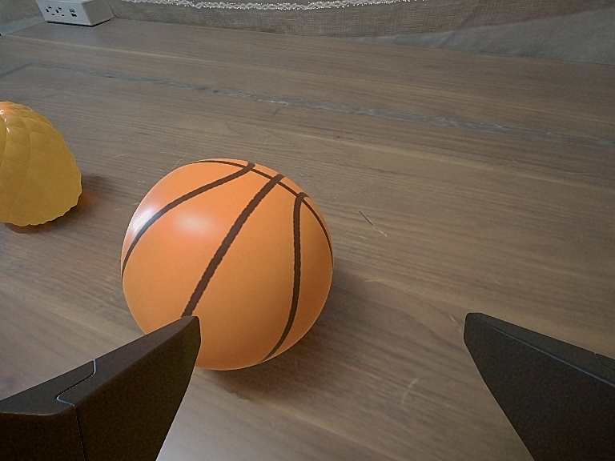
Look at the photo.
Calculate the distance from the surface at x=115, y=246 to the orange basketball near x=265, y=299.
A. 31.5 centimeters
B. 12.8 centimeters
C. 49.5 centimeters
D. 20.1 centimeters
D.
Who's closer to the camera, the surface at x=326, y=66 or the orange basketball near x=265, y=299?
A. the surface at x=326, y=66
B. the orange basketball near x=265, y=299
B.
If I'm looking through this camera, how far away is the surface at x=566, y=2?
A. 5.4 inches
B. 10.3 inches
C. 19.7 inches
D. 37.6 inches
C.
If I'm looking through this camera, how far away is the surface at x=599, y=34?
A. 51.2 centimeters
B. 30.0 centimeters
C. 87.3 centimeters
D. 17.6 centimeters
A.
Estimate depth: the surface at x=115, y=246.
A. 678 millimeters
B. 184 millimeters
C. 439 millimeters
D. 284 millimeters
D.
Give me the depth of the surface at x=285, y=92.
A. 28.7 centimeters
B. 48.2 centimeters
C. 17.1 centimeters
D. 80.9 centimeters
B.
